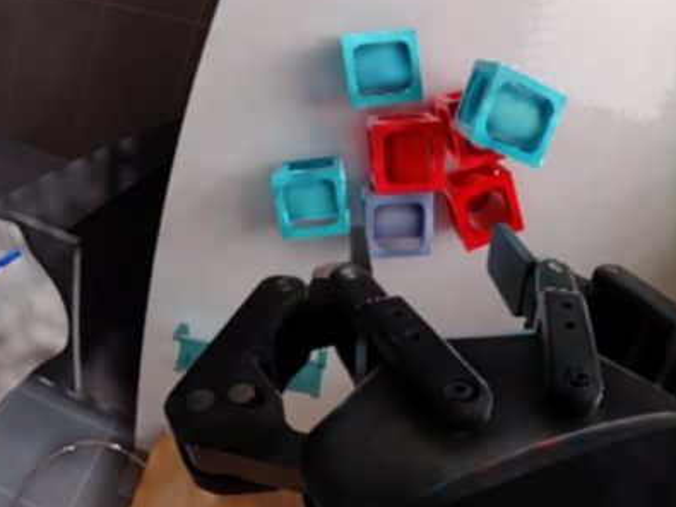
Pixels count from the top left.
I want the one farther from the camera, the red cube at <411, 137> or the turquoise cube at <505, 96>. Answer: Measured from the camera, the farther of the red cube at <411, 137> and the turquoise cube at <505, 96> is the red cube.
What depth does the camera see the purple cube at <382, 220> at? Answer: Measured from the camera, the purple cube at <382, 220> is 28 centimetres away.
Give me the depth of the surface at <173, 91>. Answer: Seen from the camera, the surface at <173, 91> lies at a depth of 104 centimetres.
